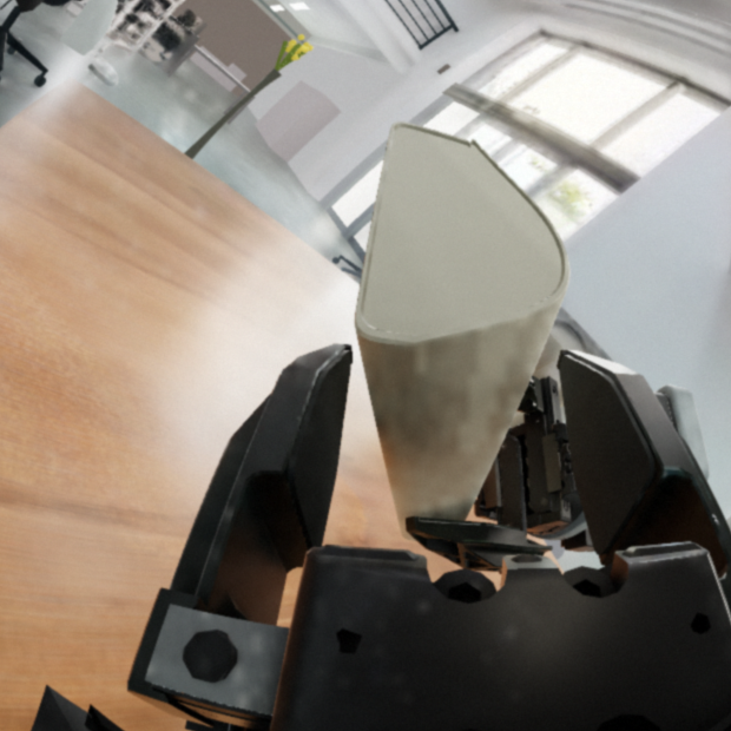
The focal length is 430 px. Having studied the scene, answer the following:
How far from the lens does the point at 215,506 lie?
6.3 cm

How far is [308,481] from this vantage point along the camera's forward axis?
0.070 m

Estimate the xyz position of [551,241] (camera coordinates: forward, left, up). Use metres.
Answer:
(0.068, -0.031, 0.022)

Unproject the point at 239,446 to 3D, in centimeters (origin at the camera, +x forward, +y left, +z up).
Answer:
(7.4, 2.2, -1.4)

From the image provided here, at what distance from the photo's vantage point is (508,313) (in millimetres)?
60

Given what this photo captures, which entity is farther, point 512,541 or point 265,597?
point 512,541

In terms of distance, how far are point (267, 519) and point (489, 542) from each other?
0.355ft

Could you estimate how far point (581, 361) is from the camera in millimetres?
90

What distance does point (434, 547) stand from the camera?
0.154 m

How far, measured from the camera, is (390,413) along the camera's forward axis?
0.078 meters

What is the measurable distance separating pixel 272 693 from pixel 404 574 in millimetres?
16

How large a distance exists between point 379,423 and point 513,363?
29mm

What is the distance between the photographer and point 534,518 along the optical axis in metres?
0.187

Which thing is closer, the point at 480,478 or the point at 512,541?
the point at 480,478

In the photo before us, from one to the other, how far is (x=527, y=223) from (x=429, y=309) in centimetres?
2.7

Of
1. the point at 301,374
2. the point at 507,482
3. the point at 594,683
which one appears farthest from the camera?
the point at 507,482

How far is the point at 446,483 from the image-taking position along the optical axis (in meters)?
0.119
